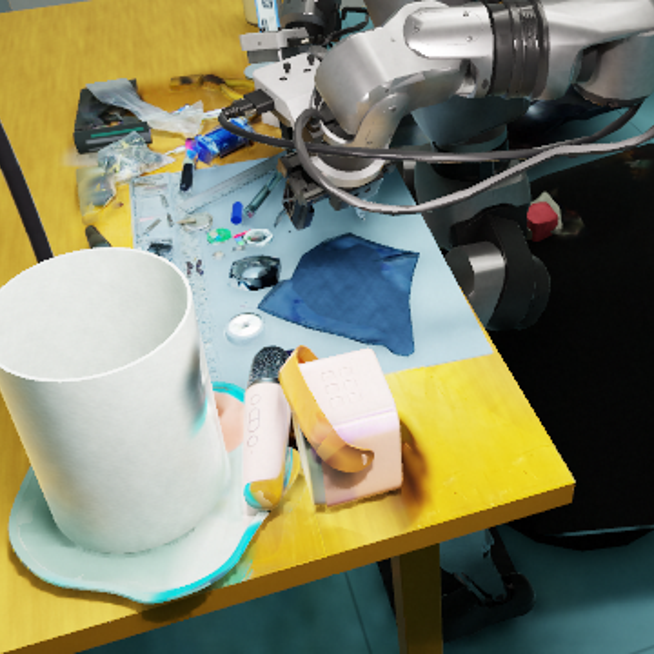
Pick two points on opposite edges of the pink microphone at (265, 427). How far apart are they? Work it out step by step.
True size ≈ 3.1 cm
Opposite edges: (243, 427), (288, 427)
Size in the image = 288 - 243 = 45 px
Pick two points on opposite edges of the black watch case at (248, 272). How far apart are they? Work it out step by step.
True size ≈ 4.7 cm
Opposite edges: (229, 272), (279, 272)
Size in the image = 279 - 229 = 50 px
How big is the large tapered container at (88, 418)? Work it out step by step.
True size ≈ 20.2 cm
Opposite edges: (61, 256), (175, 539)
Size in the image = √((175 - 61)² + (539 - 256)²) = 305 px
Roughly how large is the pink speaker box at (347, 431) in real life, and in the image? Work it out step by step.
True size ≈ 10.2 cm
Opposite edges: (328, 357), (365, 497)
Size in the image = √((365 - 328)² + (497 - 357)²) = 145 px
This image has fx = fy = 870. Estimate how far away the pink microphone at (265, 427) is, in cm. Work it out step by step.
Depth = focal length · true size / size in the image = 870 · 3.1 / 45 = 59.9 cm
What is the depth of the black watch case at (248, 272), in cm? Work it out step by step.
Depth = focal length · true size / size in the image = 870 · 4.7 / 50 = 81.8 cm
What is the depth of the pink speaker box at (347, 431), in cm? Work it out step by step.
Depth = focal length · true size / size in the image = 870 · 10.2 / 145 = 61.2 cm
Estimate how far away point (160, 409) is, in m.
0.52
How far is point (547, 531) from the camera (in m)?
0.97
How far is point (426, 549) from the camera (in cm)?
71.3
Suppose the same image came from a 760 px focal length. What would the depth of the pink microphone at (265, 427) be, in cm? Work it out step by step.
Depth = focal length · true size / size in the image = 760 · 3.1 / 45 = 52.4 cm
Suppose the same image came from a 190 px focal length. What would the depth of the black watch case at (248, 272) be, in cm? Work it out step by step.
Depth = focal length · true size / size in the image = 190 · 4.7 / 50 = 17.9 cm
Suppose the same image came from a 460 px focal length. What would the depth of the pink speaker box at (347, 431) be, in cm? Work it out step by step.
Depth = focal length · true size / size in the image = 460 · 10.2 / 145 = 32.4 cm
